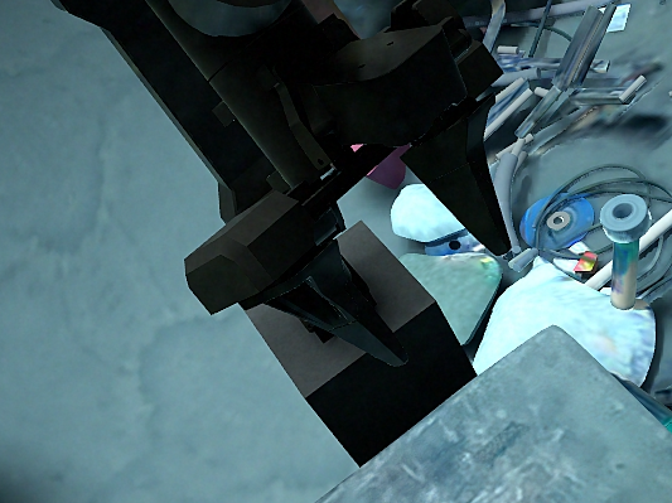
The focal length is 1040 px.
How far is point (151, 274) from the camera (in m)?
1.656
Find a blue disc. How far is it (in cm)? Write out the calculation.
Location: (549, 233)
Edge pixels: (538, 243), (592, 207)
Size in pixels = sqrt((592 - 538)^2 + (243 - 207)^2) = 65 px
Physical size ≈ 8.8 cm
Depth = focal length * physical size / size in pixels = 1040 * 8.8 / 65 = 140.8 cm
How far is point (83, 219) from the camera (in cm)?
181.7
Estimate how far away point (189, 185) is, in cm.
176.5
